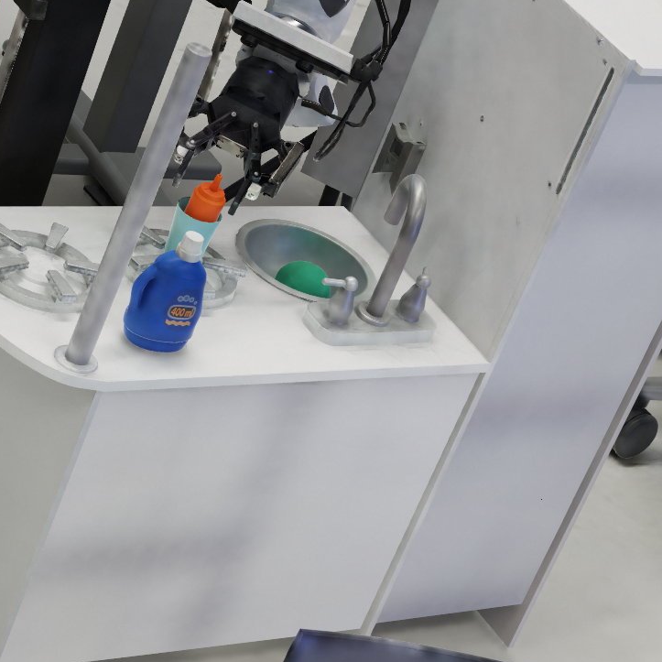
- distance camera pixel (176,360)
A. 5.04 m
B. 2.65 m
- B
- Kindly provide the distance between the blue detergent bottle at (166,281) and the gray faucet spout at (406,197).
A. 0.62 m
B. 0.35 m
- B
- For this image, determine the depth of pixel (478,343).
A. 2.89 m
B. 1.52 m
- A
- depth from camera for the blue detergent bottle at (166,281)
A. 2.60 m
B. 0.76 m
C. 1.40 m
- A
